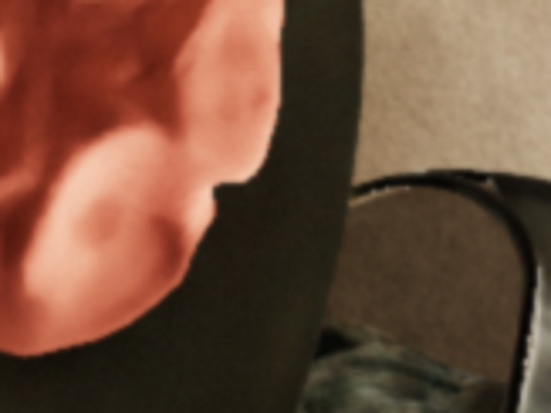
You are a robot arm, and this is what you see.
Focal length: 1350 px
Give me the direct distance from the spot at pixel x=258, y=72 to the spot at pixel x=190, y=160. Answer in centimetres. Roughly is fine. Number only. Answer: 4
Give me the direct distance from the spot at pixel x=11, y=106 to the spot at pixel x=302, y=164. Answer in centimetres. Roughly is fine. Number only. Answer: 21
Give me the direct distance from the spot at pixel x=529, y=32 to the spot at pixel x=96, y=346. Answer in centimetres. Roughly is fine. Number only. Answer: 98
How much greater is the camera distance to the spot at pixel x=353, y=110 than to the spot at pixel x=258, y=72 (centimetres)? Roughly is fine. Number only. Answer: 21
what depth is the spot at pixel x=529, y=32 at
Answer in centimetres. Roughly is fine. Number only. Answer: 143
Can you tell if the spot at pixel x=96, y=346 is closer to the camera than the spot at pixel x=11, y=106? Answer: No
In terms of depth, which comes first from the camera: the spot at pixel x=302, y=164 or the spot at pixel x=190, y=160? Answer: spot at pixel x=190, y=160
